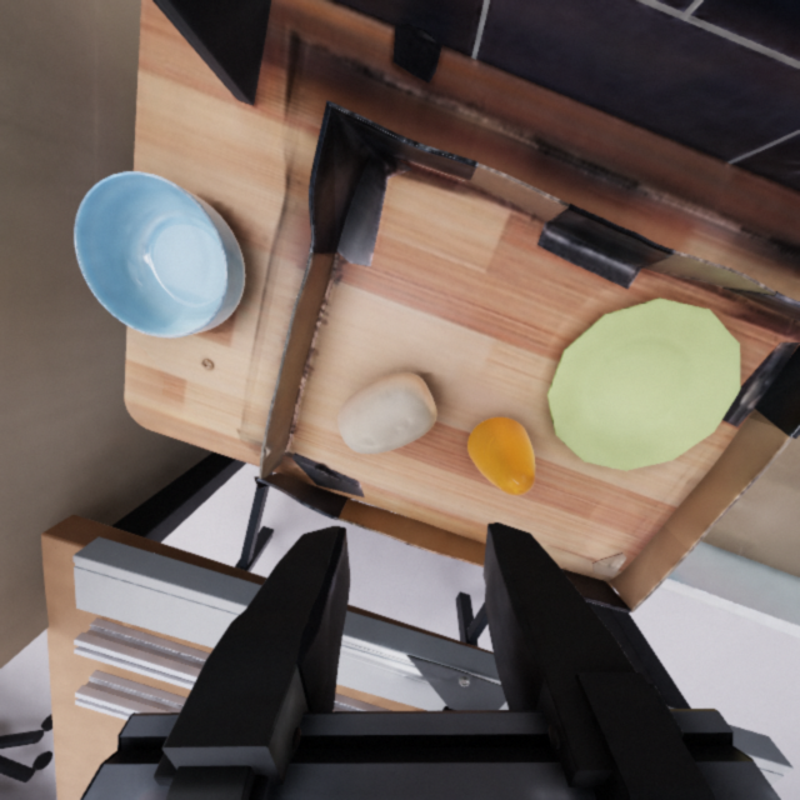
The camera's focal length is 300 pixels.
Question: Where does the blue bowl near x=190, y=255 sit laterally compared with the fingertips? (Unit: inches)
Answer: left by 4.7 inches

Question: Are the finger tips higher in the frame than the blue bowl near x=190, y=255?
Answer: no

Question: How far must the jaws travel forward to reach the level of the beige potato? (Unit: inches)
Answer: about 2.8 inches

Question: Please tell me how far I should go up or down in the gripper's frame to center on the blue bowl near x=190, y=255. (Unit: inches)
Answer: up by 3.1 inches

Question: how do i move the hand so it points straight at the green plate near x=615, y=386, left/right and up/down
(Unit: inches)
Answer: right by 4.7 inches, then up by 0.5 inches

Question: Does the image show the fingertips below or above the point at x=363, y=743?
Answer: above

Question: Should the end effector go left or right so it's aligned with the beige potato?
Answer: left

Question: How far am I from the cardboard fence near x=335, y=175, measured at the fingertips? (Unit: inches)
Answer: about 6.3 inches

